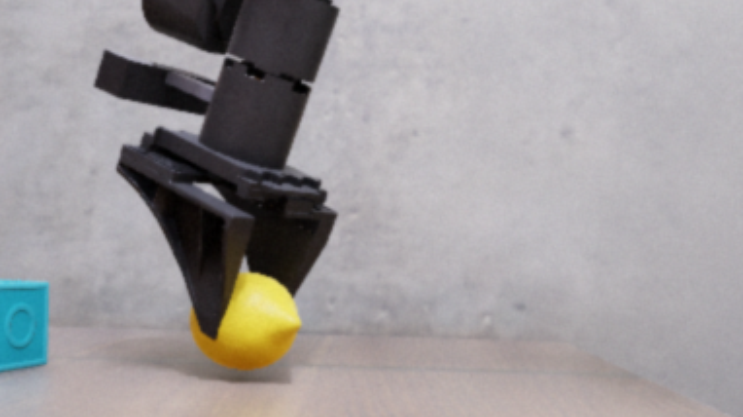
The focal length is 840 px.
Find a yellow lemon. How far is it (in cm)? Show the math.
Location: (249, 330)
Edge pixels: (204, 353), (289, 296)
Size in pixels = sqrt((289 - 204)**2 + (353 - 296)**2) = 102 px
Real size ~ 6.2 cm
Distance from the camera = focal length * real size / size in pixels = 840 * 6.2 / 102 = 51.1 cm
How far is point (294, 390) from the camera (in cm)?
46.8
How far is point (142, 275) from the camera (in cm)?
82.5
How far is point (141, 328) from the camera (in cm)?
82.2
